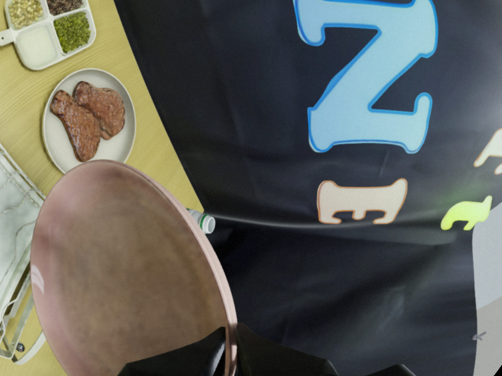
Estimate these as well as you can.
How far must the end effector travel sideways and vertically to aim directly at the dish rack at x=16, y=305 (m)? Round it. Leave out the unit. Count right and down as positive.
(-0.35, 0.11)
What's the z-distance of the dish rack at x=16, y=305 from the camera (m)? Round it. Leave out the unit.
0.19
